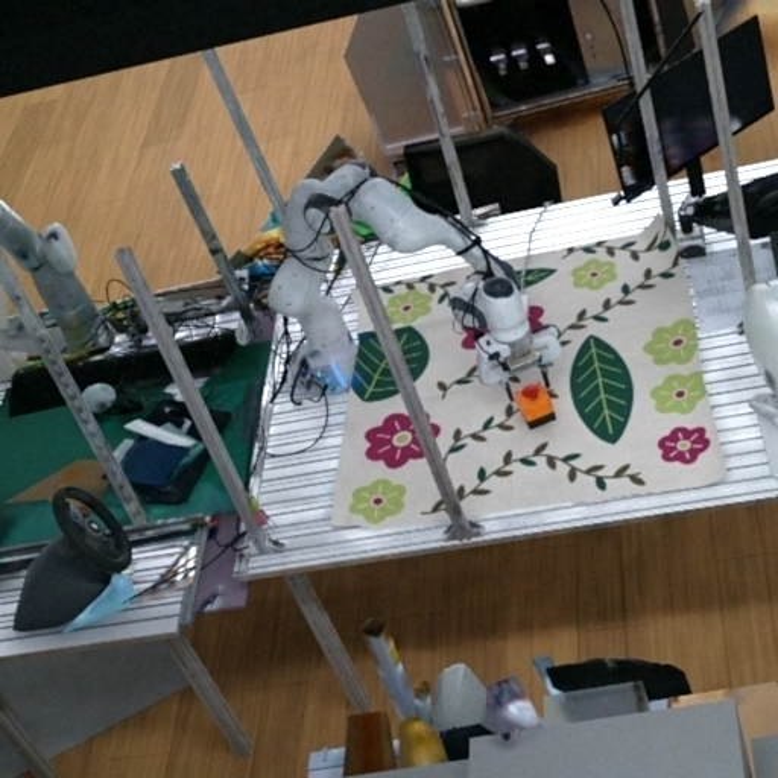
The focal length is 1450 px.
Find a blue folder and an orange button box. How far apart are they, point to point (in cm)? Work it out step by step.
Blue folder: at (152, 464), depth ≈ 381.7 cm
Orange button box: at (531, 409), depth ≈ 343.2 cm
Gap in the image plane ≈ 96.9 cm
Depth gap = 381.7 - 343.2 = 38.5 cm
Straight-line distance = sqrt(gap in the image plane^2 + depth gap^2) = sqrt(96.9^2 + 38.5^2) = 104.3 cm
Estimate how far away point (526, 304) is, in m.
3.769
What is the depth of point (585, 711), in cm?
261.5
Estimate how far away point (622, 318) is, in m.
3.666
